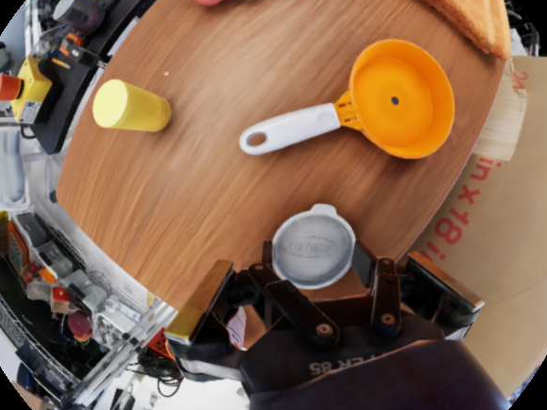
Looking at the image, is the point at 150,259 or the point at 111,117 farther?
the point at 150,259

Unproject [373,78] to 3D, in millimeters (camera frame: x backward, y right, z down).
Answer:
(-139, 79, -98)

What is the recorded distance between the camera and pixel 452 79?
0.139m

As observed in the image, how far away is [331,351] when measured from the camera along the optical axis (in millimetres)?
62

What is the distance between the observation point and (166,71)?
5.51 inches

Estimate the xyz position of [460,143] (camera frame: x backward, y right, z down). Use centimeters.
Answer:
(-15.5, 18.7, -6.0)

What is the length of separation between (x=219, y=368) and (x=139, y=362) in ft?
4.739

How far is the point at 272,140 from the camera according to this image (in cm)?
12.6

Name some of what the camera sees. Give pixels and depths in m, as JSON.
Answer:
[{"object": "bar clamp", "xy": [83, 59], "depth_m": 0.136}, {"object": "orange toy pan", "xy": [398, 106], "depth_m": 0.143}, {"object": "yellow emergency stop box", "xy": [40, 111], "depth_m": 0.160}, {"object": "metal container", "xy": [321, 239], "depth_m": 0.163}, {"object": "yellow cylinder", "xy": [153, 113], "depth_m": 0.123}, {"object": "grey cylinder", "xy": [93, 28], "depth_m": 0.140}]

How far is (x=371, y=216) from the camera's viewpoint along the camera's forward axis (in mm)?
172

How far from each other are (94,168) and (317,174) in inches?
8.16

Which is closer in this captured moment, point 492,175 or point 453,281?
point 453,281

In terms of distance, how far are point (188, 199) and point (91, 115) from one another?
0.136m

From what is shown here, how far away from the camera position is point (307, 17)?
0.130 meters

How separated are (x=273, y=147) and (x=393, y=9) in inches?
7.32

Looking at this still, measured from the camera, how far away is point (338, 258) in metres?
0.167

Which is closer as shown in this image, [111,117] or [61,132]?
[111,117]

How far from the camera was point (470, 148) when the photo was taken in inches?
6.14
